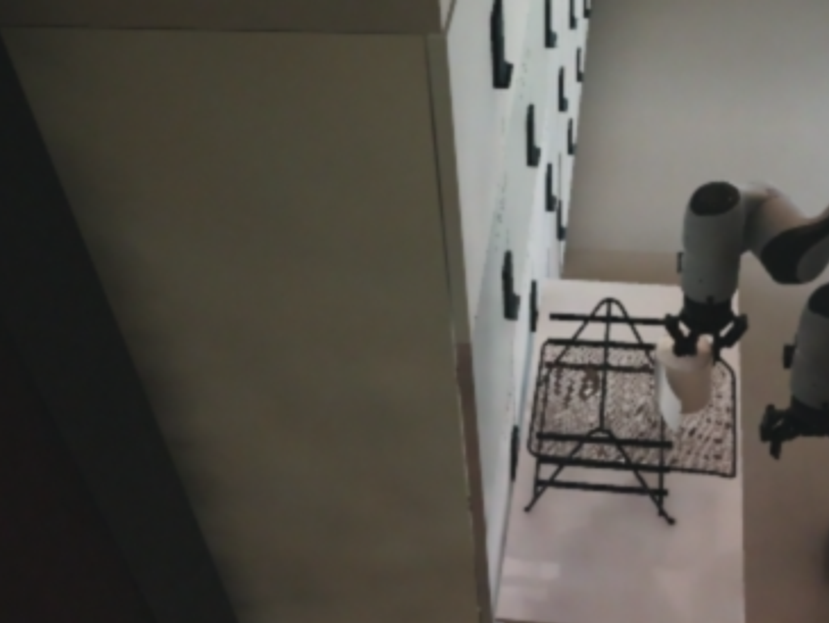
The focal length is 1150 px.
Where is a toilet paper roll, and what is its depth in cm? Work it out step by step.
Pixel: (696, 378)
Endpoints: (654, 384), (713, 384)
Apparent size = 713 - 654 = 59 px
Real size ≈ 9.5 cm
Distance = focal length · real size / apparent size = 1150 · 9.5 / 59 = 185.2 cm
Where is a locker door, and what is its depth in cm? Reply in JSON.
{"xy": [500, 305], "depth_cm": 174.8}
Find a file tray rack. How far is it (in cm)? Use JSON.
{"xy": [548, 460], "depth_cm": 190.8}
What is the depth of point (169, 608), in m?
1.712
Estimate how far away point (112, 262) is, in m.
1.400
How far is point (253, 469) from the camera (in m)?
1.686
